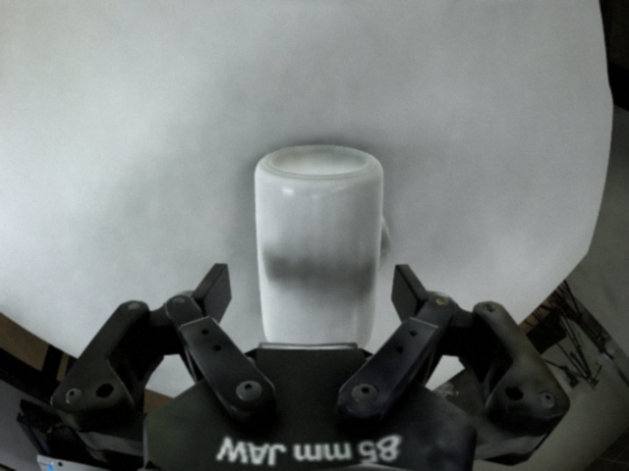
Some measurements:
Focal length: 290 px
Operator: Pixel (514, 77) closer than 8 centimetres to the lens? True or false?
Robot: False
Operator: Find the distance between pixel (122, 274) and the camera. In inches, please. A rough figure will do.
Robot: Maybe 7 inches.
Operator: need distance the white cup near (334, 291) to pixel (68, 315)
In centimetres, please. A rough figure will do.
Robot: I'd say 25 centimetres.
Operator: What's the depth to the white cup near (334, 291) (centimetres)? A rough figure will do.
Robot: It's 15 centimetres away.
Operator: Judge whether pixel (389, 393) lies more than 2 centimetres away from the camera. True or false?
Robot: True
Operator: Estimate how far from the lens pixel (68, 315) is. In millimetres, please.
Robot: Close to 190 millimetres.
